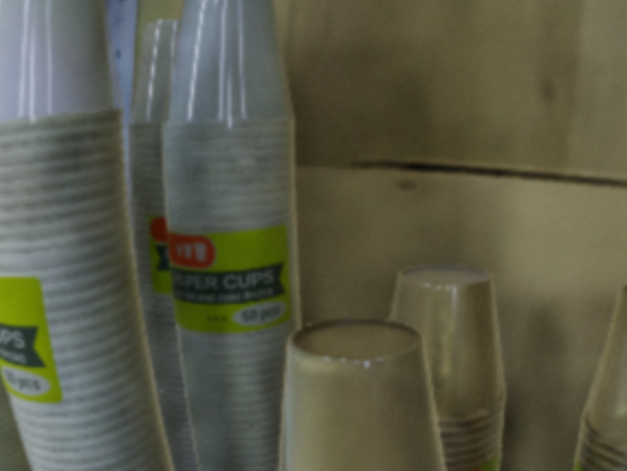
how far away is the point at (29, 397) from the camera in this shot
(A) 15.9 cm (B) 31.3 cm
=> A
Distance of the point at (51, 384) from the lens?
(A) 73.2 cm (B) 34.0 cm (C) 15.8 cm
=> C
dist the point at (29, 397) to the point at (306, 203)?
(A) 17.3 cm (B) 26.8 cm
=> A
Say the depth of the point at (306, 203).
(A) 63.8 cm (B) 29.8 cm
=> B
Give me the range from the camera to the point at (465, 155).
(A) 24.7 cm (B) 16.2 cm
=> A
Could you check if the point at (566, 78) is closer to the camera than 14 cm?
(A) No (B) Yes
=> A
